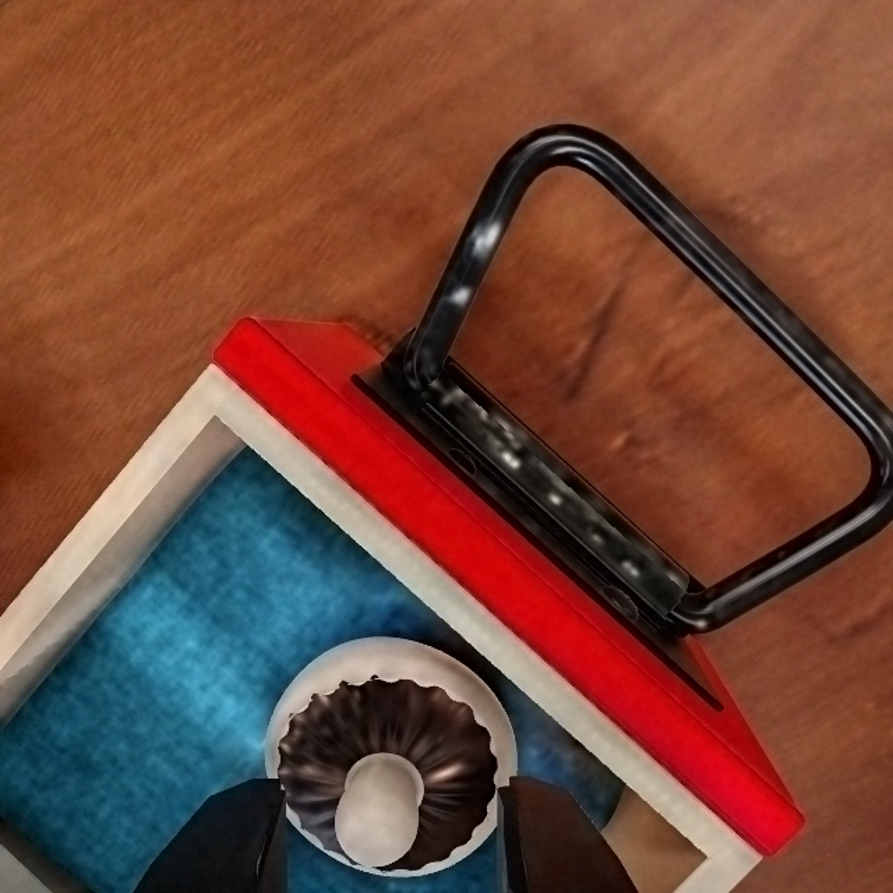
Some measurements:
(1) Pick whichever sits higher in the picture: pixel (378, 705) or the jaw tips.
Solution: pixel (378, 705)
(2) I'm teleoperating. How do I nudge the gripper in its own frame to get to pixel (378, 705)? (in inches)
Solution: left: 0.1 inches; up: 0.6 inches; forward: 0.6 inches
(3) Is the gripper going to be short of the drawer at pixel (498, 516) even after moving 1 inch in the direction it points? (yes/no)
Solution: no
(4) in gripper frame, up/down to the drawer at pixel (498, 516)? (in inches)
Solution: up: 2.0 inches
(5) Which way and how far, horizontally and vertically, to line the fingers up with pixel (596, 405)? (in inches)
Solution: right: 1.7 inches; up: 2.5 inches
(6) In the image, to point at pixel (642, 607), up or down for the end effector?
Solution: up
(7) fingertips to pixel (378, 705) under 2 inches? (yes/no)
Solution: yes
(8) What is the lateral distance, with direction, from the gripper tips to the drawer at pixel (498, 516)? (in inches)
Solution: right: 0.7 inches
